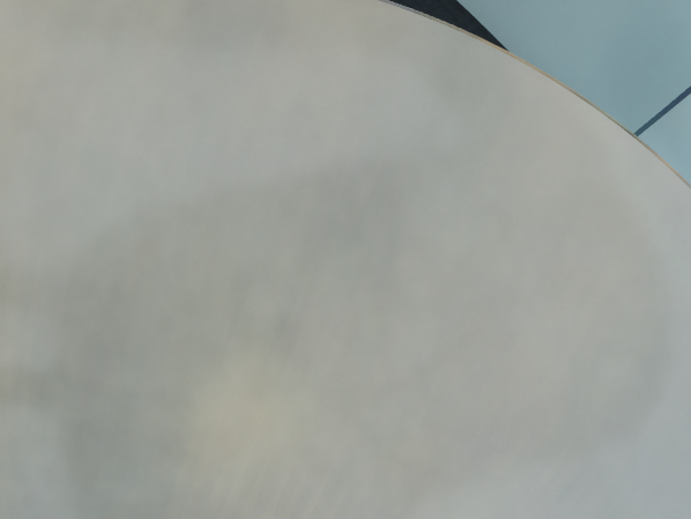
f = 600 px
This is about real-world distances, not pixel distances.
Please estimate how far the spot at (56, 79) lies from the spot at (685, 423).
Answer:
0.288 m
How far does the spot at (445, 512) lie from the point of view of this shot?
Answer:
0.191 m
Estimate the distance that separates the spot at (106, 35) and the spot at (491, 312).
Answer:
0.186 m
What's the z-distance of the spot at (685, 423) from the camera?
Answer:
0.211 m
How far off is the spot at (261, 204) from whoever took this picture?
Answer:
0.210 m
